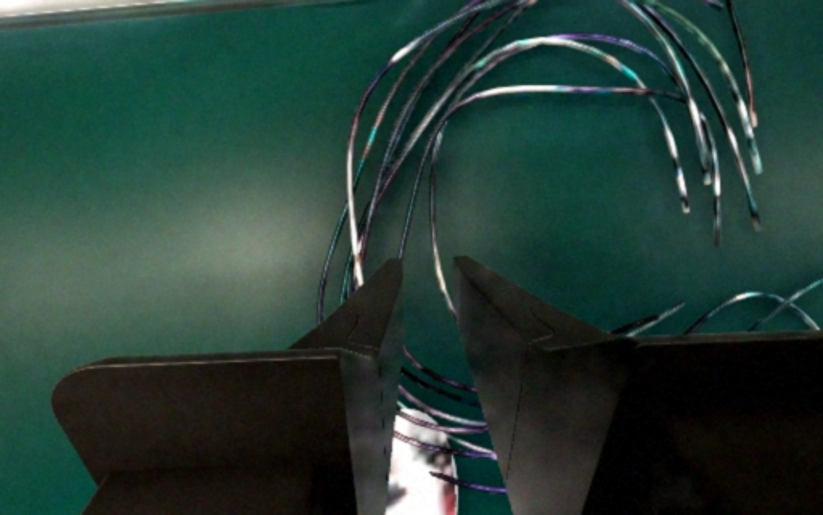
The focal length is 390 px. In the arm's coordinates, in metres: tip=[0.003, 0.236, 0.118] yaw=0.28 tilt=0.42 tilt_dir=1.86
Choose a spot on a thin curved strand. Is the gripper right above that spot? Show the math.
Thin curved strand: at (531, 87)
Going straight down, the gripper lands at: (419, 264)
Gap right in the picture: about 0.041 m
Gap up in the picture: about 0.064 m
Picture right, in the arm's axes = (cos(yaw), sin(yaw)) = (cos(0.28), sin(0.28)) = (0.961, 0.276)
Picture up, in the arm's axes = (-sin(yaw), cos(yaw)) = (-0.276, 0.961)
Move = gap right * picture right + gap up * picture up = 0.041 * (0.961, 0.276) + 0.064 * (-0.276, 0.961) = (0.022, 0.073) m
New position = tip + move = (0.003, 0.236) + (0.022, 0.073) = (0.025, 0.309) m
Distance to move = sqrt(0.022^2 + 0.073^2) = 0.076 m
Lined up (within 0.02 m)? 0.076 >= 0.02, so no
